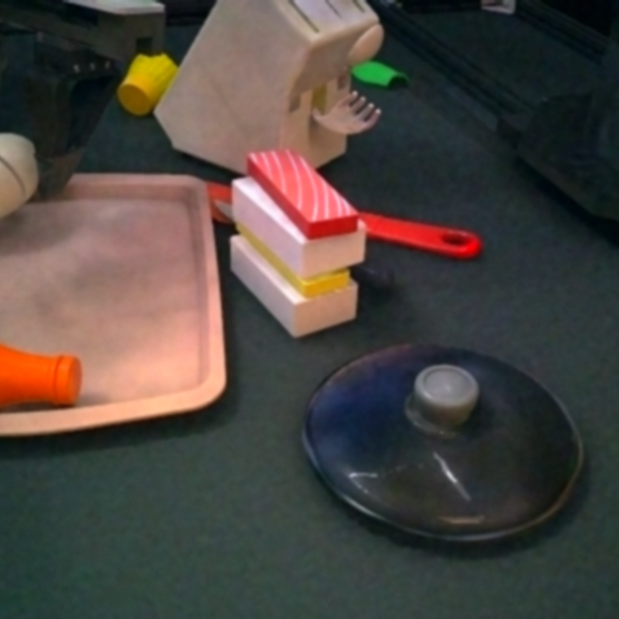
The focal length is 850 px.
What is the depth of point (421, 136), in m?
0.638
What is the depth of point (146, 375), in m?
0.388
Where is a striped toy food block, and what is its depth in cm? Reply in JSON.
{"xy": [294, 188], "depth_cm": 41.2}
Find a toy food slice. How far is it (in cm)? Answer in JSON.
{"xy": [335, 279], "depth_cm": 41.4}
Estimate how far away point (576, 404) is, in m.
0.401
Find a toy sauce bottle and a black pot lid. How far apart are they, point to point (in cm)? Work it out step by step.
Toy sauce bottle: at (10, 379), depth ≈ 34.7 cm
Black pot lid: at (506, 460), depth ≈ 34.2 cm
Gap in the image plane ≈ 20.3 cm
Depth gap = 34.7 − 34.2 = 0.5 cm
Straight-line distance = √(gap in the image plane² + depth gap²) = √(20.3² + 0.5²) = 20.3 cm
